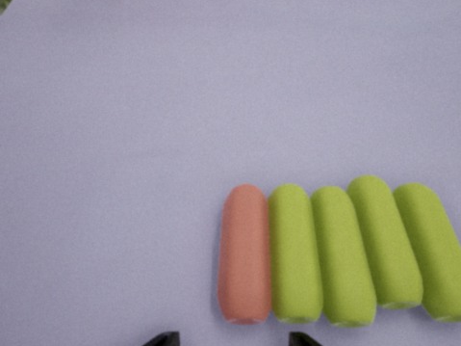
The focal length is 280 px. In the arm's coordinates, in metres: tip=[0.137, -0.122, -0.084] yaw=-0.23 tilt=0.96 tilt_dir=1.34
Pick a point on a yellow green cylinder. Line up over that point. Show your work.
Yellow green cylinder: pixel (395, 269)
Spot straight below the gripper: (235, 339)
Gap right in the picture: about 0.055 m
Gap up in the picture: about 0.019 m
Picture right, in the arm's axes = (cos(yaw), sin(yaw)) = (cos(-0.23), sin(-0.23)) = (0.974, -0.228)
Picture up, in the arm's axes = (-sin(yaw), cos(yaw)) = (0.228, 0.974)
Move = gap right * picture right + gap up * picture up = 0.055 * (0.974, -0.228) + 0.019 * (0.228, 0.974) = (0.058, 0.006) m
New position = tip + move = (0.137, -0.122) + (0.058, 0.006) = (0.195, -0.116) m
Length of the move = sqrt(0.058^2 + 0.006^2) = 0.058 m
Lined up before the move (within 0.02 m)? 0.058 >= 0.02, so no
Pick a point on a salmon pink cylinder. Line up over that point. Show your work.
Salmon pink cylinder: pixel (244, 224)
Spot straight below the gripper: (235, 339)
Gap right in the picture: about 0.003 m
Gap up in the picture: about 0.036 m
Picture right, in the arm's axes = (cos(yaw), sin(yaw)) = (cos(-0.23), sin(-0.23)) = (0.974, -0.228)
Picture up, in the arm's axes = (-sin(yaw), cos(yaw)) = (0.228, 0.974)
Move = gap right * picture right + gap up * picture up = 0.003 * (0.974, -0.228) + 0.036 * (0.228, 0.974) = (0.011, 0.034) m
New position = tip + move = (0.137, -0.122) + (0.011, 0.034) = (0.148, -0.088) m
Length of the move = sqrt(0.011^2 + 0.034^2) = 0.036 m
Lined up before the move (within 0.02 m)? 0.036 >= 0.02, so no
